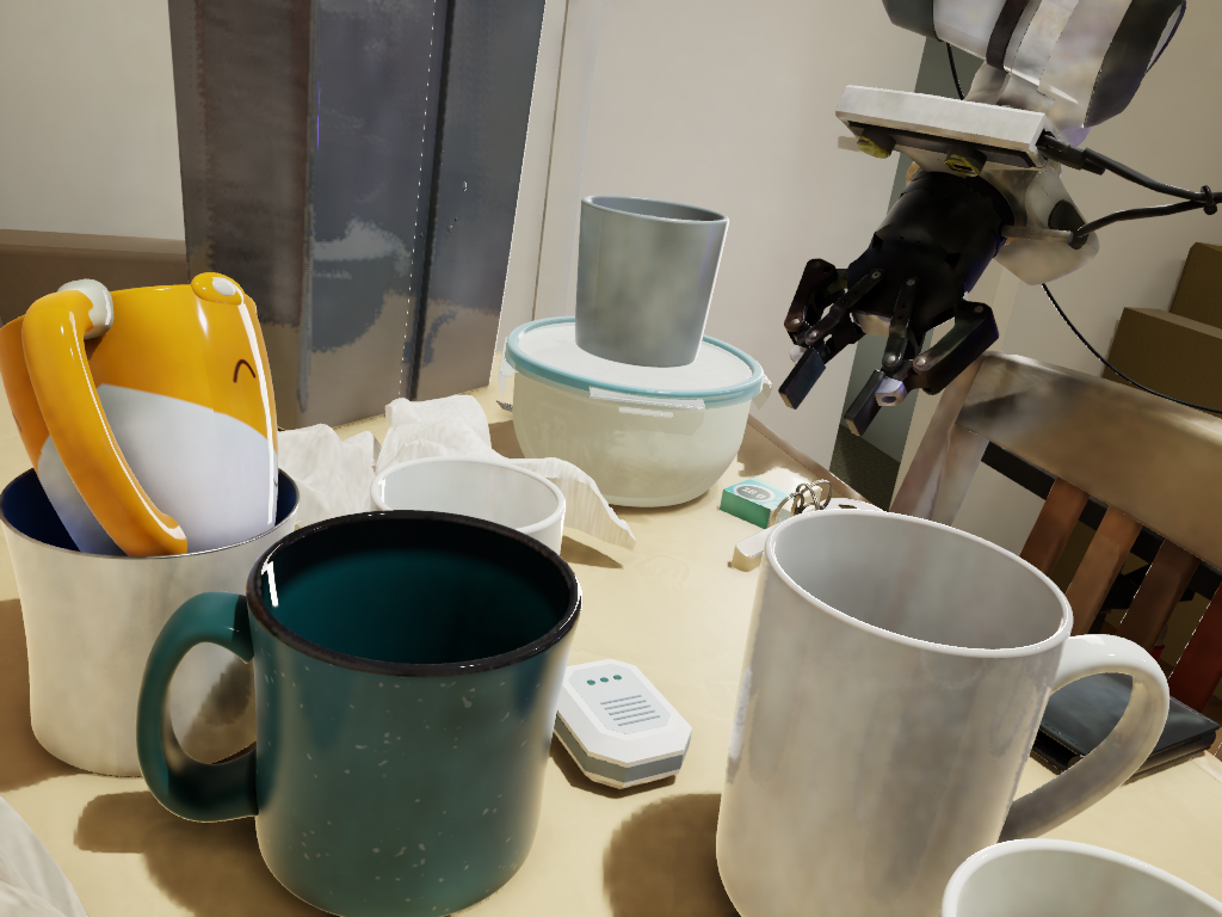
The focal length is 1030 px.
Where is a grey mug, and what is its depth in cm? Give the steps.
Pixel: (631, 288)
Edges: (577, 273), (713, 290)
Size in the image = √((713 - 577)² + (290 - 273)²) = 137 px
True size ≈ 8.2 cm
Depth = focal length · true size / size in the image = 1030 · 8.2 / 137 = 61.6 cm
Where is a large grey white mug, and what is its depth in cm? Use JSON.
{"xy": [858, 690], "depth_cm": 27.5}
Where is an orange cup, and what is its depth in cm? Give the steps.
Pixel: (110, 381)
Edges: (127, 289), (154, 556)
Size in the image = √((154 - 127)² + (556 - 289)²) = 268 px
True size ≈ 8.5 cm
Depth = focal length · true size / size in the image = 1030 · 8.5 / 268 = 32.7 cm
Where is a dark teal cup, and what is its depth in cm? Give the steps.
Pixel: (353, 703)
Edges: (145, 664), (549, 745)
Size in the image = √((549 - 145)² + (745 - 664)²) = 412 px
True size ≈ 12.2 cm
Depth = focal length · true size / size in the image = 1030 · 12.2 / 412 = 30.5 cm
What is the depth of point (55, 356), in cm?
28.6
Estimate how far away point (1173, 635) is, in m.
2.031
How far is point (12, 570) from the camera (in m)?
0.469
